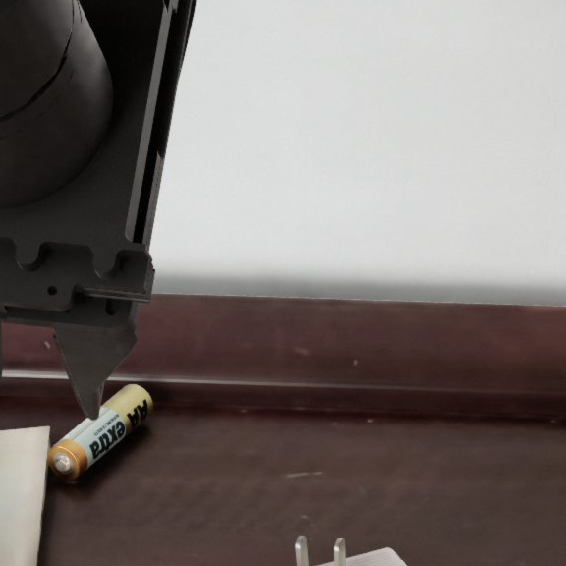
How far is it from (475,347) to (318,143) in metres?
0.096

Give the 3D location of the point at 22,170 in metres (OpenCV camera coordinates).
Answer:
(-0.064, -0.028, 1.225)

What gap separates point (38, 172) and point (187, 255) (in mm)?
603

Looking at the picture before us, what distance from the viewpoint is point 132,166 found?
1.246m

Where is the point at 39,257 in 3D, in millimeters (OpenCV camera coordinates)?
(-61, -6, 1244)

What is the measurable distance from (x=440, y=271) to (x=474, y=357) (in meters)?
0.060

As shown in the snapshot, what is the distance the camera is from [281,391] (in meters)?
1.779

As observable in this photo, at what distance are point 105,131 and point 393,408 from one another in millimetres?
543

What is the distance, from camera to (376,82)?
1787 millimetres

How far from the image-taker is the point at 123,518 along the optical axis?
1.719 metres

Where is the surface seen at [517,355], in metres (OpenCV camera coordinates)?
(0.084, 0.026, 1.772)

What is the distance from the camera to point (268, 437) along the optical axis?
1763 mm

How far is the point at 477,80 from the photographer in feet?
5.847

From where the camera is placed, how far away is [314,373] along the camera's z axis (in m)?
1.777

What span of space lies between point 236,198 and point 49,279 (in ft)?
1.889

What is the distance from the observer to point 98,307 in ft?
4.110

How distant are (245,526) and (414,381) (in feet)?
0.322

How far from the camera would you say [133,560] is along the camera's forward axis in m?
1.696
